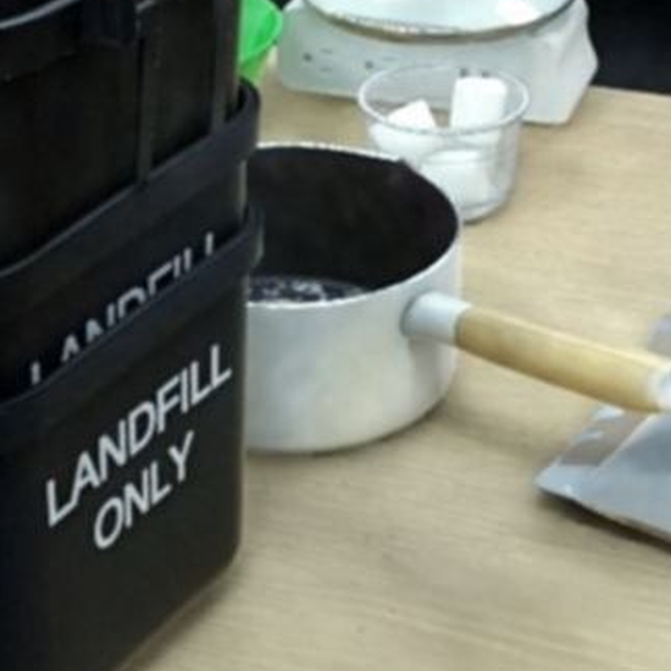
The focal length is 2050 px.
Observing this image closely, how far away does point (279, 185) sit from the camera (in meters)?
1.02

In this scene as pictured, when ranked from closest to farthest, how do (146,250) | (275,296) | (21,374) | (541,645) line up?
1. (21,374)
2. (146,250)
3. (541,645)
4. (275,296)

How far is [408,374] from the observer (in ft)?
3.00

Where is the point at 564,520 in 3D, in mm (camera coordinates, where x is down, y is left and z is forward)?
(79, -97, 875)

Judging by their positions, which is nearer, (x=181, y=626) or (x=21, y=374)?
(x=21, y=374)

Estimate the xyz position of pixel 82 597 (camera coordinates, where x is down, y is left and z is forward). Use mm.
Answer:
(92, 89, 717)

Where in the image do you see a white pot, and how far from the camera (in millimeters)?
(333,312), 876 millimeters

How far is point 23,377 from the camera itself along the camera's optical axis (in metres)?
0.65

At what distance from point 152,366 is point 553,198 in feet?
1.54

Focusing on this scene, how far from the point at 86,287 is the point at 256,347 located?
221 mm

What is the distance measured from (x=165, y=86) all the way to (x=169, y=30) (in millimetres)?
19

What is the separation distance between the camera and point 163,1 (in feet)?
2.13

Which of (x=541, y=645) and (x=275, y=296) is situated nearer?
(x=541, y=645)

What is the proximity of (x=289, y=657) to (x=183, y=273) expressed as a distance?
17.1 cm

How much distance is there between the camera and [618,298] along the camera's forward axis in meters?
1.04

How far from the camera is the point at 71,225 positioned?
64.7 centimetres

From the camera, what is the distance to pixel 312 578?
83.9cm

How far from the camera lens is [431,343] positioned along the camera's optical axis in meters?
0.92
